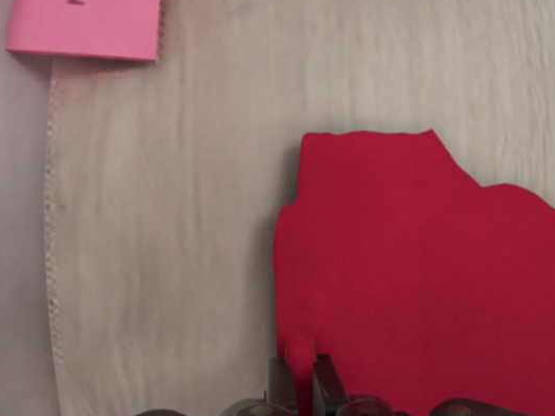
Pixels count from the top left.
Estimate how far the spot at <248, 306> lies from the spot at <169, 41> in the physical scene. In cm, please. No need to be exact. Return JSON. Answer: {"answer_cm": 10}
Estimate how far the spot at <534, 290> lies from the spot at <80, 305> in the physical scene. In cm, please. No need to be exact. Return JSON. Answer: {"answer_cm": 18}
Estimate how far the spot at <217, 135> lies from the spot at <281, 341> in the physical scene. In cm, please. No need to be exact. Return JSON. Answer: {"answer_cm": 7}
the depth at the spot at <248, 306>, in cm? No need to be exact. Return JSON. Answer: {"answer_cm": 14}
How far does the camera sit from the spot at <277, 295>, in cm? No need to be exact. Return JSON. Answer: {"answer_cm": 12}
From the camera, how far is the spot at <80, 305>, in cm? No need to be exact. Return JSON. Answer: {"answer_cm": 14}
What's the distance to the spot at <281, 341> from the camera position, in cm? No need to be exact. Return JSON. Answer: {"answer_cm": 12}
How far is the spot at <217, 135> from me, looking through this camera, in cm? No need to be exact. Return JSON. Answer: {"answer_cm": 14}
